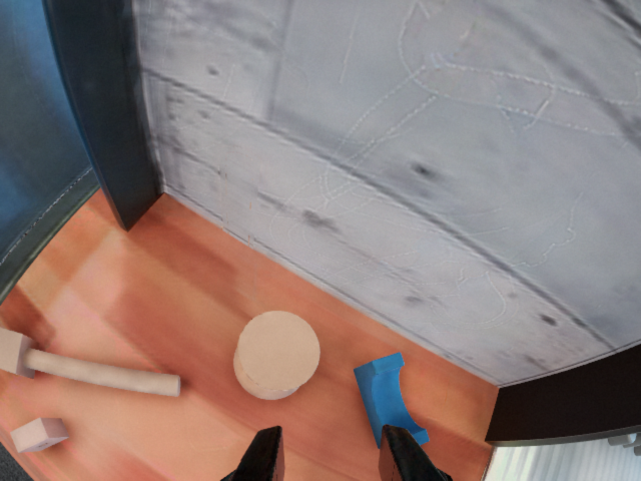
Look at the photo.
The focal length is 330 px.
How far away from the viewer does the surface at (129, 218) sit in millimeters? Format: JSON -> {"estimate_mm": 210}
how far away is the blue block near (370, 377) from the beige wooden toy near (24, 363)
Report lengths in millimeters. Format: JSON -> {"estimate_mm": 221}
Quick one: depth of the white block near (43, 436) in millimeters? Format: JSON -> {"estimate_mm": 113}
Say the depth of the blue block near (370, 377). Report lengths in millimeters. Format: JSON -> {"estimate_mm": 182}
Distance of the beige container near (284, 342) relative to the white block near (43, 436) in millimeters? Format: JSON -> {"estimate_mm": 158}
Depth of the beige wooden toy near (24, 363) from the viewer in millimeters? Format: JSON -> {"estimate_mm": 135}
